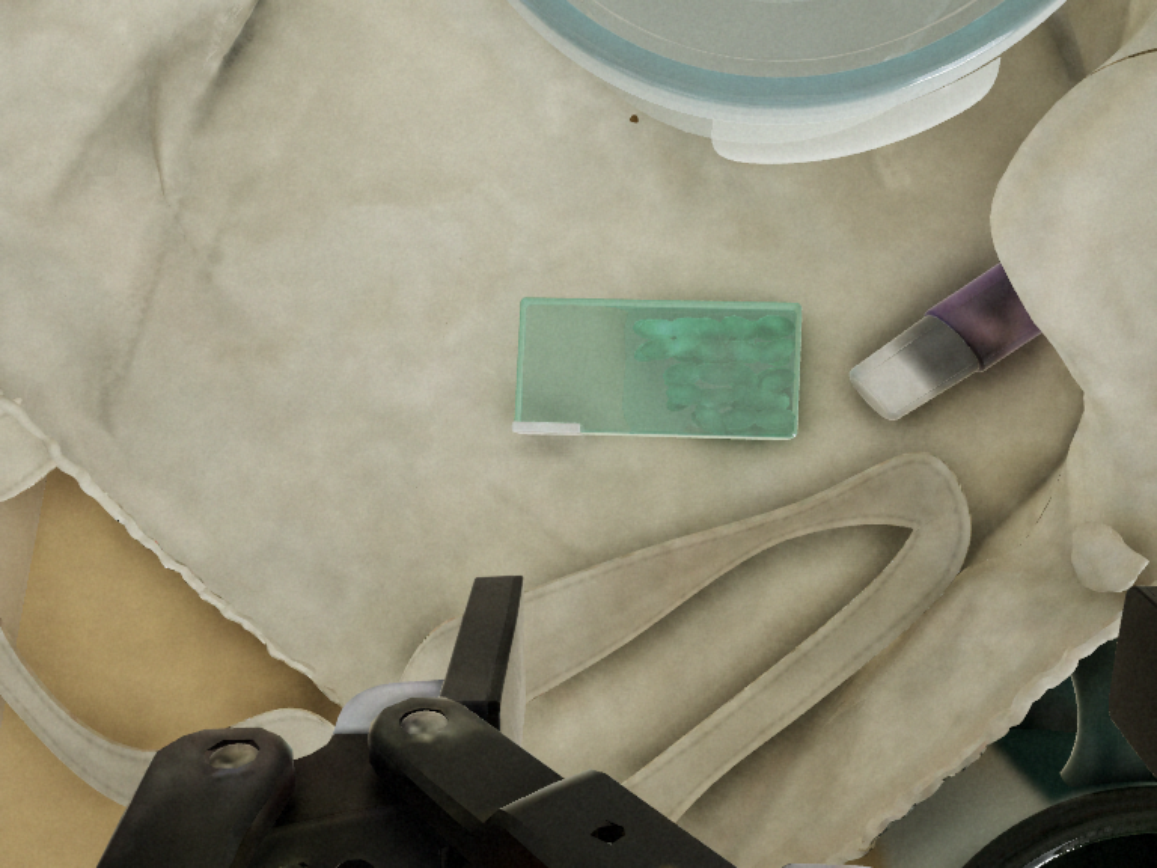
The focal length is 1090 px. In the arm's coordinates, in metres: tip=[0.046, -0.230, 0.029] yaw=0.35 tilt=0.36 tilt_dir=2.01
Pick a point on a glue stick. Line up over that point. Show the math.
Glue stick: at (946, 360)
Where the gripper would land: (741, 559)
Error right in the image ≈ 0.052 m
Error up in the image ≈ 0.051 m
Image right, in the arm's axes = (cos(yaw), sin(yaw)) = (cos(0.35), sin(0.35)) = (0.939, 0.343)
Image up, in the arm's axes = (-sin(yaw), cos(yaw)) = (-0.343, 0.939)
Move = error right × image right + error up × image up = 0.052 × (0.939, 0.343) + 0.051 × (-0.343, 0.939) = (0.031, 0.066) m
New position = tip + move = (0.046, -0.230) + (0.031, 0.066) = (0.077, -0.164) m
Distance to move = √(0.031² + 0.066²) = 0.073 m
Lined up before the move (within 0.02 m)? 0.073 ≥ 0.02, so no
